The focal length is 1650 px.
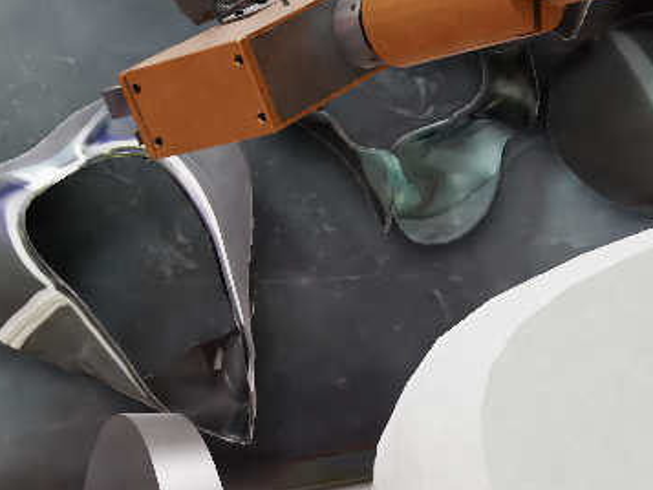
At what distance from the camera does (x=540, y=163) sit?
3.535ft

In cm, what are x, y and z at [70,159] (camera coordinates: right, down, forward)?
(-15.3, -5.1, 98.1)

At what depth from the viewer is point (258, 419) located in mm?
997

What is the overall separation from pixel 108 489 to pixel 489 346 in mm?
132

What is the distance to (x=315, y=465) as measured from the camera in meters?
0.99

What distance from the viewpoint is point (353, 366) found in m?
1.02

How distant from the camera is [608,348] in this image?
375 mm

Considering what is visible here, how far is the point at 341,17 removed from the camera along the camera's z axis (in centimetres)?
74.6

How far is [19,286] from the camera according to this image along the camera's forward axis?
3.110 ft

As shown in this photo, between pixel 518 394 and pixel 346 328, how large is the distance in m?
0.66

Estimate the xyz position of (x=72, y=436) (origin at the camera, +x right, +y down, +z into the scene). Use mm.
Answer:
(-151, 113, 982)

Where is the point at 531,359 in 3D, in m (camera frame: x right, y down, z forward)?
(0.046, 0.026, 0.373)

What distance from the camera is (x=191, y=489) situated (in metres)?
0.39

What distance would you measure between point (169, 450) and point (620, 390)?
11.2cm

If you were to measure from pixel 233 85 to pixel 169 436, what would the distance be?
32.3 centimetres

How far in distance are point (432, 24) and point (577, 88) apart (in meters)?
0.38

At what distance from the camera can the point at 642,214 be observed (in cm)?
107.0
